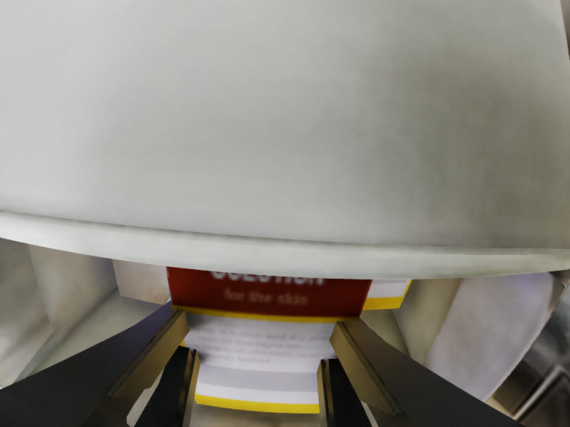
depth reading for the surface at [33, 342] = 3.7 inches
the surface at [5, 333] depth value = 3.0 inches
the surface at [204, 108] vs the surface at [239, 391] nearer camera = The surface at [204, 108]
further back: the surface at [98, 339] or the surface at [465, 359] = The surface at [98, 339]
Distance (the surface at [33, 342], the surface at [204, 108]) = 6.2 inches
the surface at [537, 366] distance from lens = 3.4 inches
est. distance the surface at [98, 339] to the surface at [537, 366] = 9.7 inches
